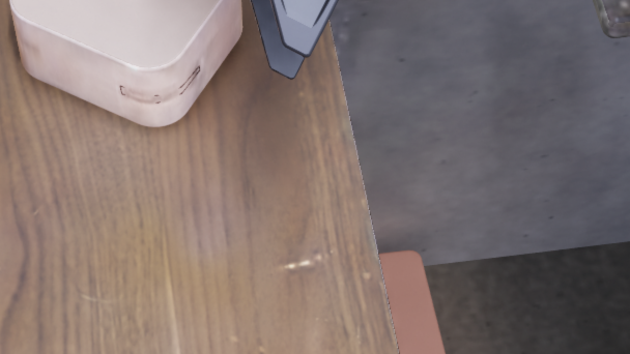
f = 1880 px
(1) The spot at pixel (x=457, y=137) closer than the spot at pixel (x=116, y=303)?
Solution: no
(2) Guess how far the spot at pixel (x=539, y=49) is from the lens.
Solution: 172.1 centimetres
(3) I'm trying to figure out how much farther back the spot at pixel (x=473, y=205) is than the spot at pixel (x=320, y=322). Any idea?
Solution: 96.3 centimetres
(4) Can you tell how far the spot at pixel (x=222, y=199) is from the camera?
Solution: 99.0 centimetres
